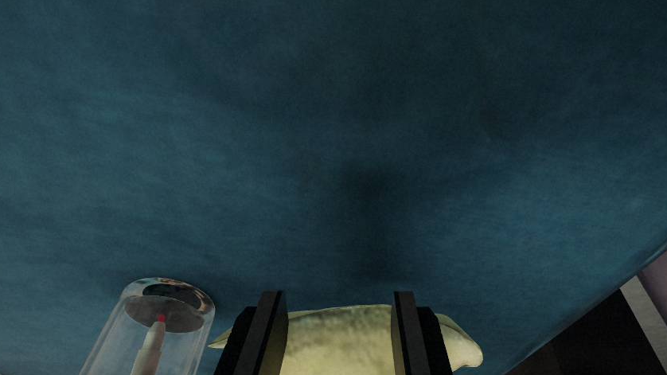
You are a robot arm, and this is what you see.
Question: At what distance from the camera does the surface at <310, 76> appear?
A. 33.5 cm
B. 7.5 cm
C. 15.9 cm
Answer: C.

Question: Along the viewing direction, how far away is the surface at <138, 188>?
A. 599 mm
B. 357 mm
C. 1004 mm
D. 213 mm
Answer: D.

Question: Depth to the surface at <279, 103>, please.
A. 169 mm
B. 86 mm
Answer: A.

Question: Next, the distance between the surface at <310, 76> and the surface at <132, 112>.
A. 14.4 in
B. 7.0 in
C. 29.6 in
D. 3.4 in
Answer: D.

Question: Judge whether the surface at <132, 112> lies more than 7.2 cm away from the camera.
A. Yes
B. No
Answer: A.

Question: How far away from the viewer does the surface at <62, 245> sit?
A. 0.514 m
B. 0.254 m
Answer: B.

